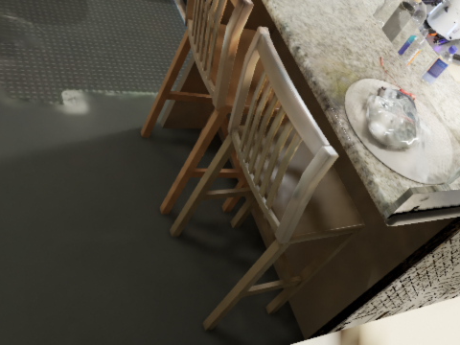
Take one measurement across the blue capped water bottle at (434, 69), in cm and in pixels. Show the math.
Physical size ≈ 15.2 cm
Edges: (423, 82), (449, 53)
Apparent size = sqrt((449 - 423)^2 + (82 - 53)^2) = 39 px
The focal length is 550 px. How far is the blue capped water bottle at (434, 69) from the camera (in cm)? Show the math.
Depth = focal length * physical size / apparent size = 550 * 15.2 / 39 = 214.4 cm
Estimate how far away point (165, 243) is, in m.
2.310
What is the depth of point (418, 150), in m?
1.700
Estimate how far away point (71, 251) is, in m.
2.093
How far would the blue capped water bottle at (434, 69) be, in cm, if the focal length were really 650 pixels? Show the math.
Depth = focal length * physical size / apparent size = 650 * 15.2 / 39 = 253.3 cm
